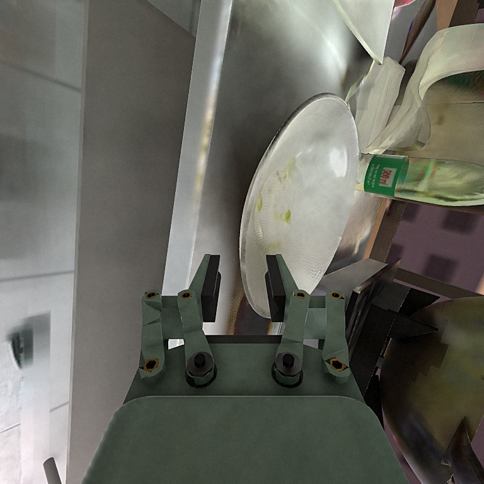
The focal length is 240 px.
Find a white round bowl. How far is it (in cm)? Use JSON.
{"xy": [317, 166], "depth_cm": 31.1}
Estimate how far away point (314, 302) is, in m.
0.135
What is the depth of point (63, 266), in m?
0.841
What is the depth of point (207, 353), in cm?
9.8
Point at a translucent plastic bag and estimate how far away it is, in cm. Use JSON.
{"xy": [455, 48], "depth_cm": 33.2}
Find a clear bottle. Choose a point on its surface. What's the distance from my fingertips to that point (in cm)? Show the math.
Where the fingertips would meet: pixel (243, 266), depth ≈ 19.1 cm
Clear bottle: pixel (454, 183), depth ≈ 30.6 cm
Ahead = object depth - fingertip depth = 30.6 - 19.1 = 11.5 cm
Right of the fingertips ≈ 27.1 cm
Down from the fingertips ≈ -9.4 cm
Straight-line distance = √(ahead² + right² + down²) = √(11.5² + 27.1² + (-9.4)²) = 30.9 cm
